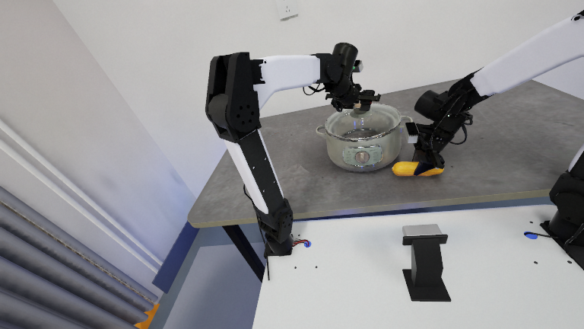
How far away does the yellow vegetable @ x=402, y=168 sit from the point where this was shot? 63.6 centimeters
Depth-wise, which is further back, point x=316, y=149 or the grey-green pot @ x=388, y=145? point x=316, y=149
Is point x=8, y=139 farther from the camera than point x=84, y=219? no
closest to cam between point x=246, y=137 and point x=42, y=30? point x=246, y=137
